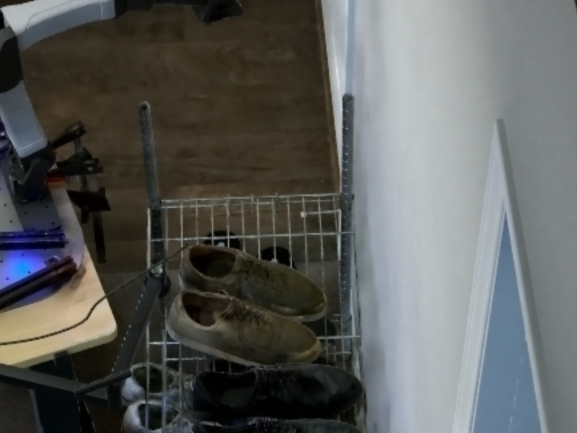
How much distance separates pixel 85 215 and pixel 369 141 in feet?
1.816

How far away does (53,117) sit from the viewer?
469.0 centimetres

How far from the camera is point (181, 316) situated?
3.536 m

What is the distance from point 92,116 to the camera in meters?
4.692

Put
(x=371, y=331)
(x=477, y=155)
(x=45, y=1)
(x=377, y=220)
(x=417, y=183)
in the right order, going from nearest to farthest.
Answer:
(x=477, y=155) → (x=417, y=183) → (x=45, y=1) → (x=377, y=220) → (x=371, y=331)

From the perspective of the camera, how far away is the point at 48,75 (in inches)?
187.85

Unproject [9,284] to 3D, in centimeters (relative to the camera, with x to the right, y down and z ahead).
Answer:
(-49.5, 12.1, 342.4)

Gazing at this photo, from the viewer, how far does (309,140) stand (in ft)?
15.240

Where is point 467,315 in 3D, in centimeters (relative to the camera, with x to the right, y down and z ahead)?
(21.3, 11.8, 231.3)

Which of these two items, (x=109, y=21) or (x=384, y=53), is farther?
(x=109, y=21)

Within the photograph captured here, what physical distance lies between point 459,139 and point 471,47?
177 mm

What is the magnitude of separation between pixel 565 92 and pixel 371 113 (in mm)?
1961

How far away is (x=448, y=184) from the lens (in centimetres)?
244.0

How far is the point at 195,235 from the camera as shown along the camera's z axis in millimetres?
4479

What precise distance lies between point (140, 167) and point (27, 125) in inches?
49.14

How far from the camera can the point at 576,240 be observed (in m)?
1.586

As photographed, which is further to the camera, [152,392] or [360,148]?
[152,392]
